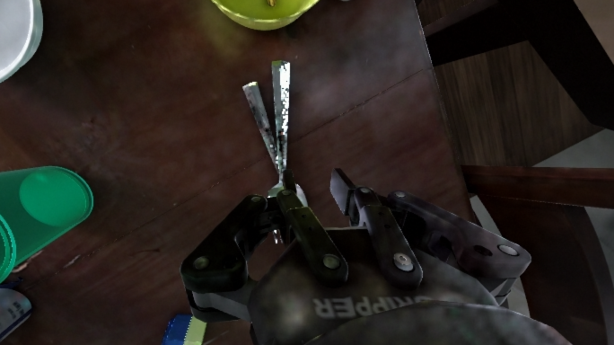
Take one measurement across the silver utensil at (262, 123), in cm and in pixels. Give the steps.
Physical size ≈ 9.3 cm
Opposite edges: (249, 83), (279, 172)
Size in the image = √((279 - 249)² + (172 - 83)²) = 94 px
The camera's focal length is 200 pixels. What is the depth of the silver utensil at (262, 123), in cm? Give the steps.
Depth = focal length · physical size / size in the image = 200 · 9.3 / 94 = 19.8 cm
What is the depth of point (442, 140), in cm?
23.7
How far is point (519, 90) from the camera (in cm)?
104.6
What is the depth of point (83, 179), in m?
0.206
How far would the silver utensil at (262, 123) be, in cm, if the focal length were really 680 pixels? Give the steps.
Depth = focal length · physical size / size in the image = 680 · 9.3 / 94 = 67.3 cm
